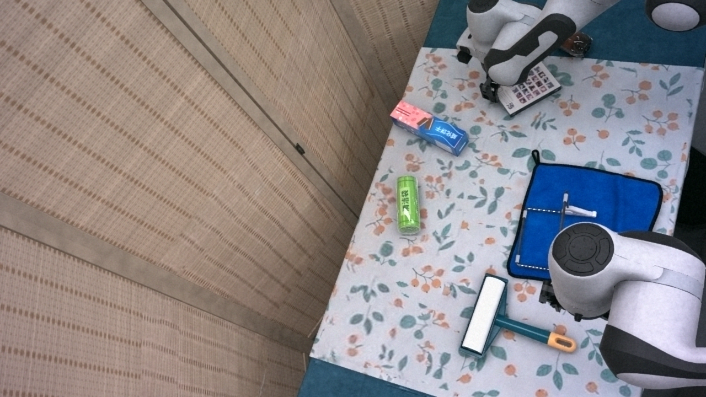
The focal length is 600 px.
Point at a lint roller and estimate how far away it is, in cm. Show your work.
Location: (494, 301)
Edge pixels: (471, 311), (575, 348)
Size in pixels = √((575 − 471)² + (348 − 311)²) = 110 px
Physical size ≈ 22.4 cm
Distance = focal length × physical size ÷ size in pixels = 600 × 22.4 ÷ 110 = 122.2 cm
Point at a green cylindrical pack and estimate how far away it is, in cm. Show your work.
Location: (403, 191)
Edge pixels: (406, 175), (409, 234)
Size in pixels = √((409 − 406)² + (234 − 175)²) = 59 px
Physical size ≈ 14.7 cm
Distance = focal length × physical size ÷ size in pixels = 600 × 14.7 ÷ 59 = 149.5 cm
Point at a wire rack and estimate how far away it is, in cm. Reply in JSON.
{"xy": [577, 212], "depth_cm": 134.9}
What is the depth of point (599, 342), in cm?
125.3
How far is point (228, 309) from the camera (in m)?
1.696
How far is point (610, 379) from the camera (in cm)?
121.9
